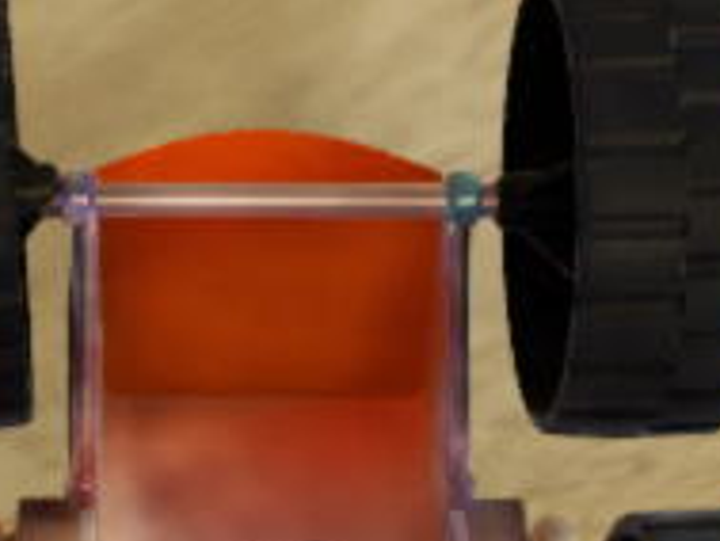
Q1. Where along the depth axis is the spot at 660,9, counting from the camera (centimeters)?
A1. 12.1

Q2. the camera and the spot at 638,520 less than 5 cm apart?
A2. no

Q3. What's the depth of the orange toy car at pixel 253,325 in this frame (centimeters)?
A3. 13.6

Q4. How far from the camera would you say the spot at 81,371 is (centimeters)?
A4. 12.5

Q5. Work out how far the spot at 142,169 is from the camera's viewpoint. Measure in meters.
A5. 0.130

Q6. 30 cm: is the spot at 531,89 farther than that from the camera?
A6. no

